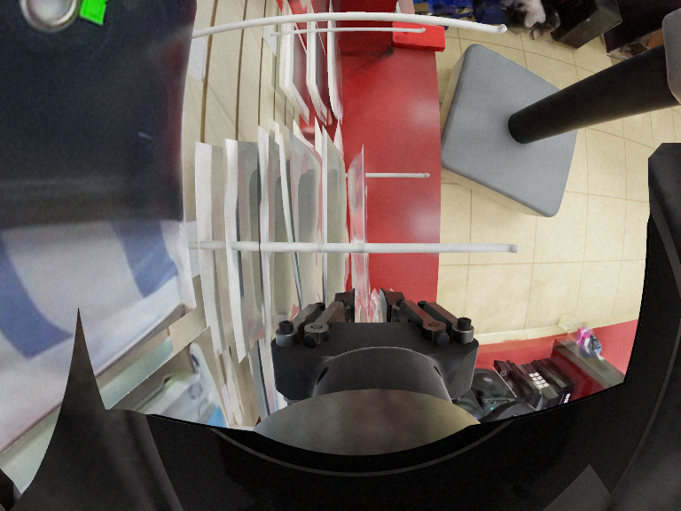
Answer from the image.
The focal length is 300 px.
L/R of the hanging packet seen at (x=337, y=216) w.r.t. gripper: left
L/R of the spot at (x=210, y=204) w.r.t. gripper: left
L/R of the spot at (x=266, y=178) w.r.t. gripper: left
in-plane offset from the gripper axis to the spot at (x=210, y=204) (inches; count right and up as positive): (-5.3, 2.8)
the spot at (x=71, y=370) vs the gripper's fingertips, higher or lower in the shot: lower
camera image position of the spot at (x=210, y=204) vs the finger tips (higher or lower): higher
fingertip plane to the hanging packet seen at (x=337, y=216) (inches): 1.1
